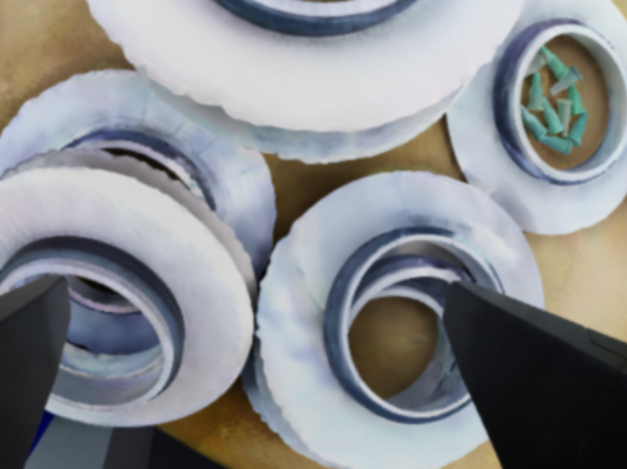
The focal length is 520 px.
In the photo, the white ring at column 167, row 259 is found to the left of the gripper.
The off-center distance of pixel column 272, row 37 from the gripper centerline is 3 mm to the right.
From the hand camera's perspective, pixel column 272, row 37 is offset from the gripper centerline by 54 mm up.
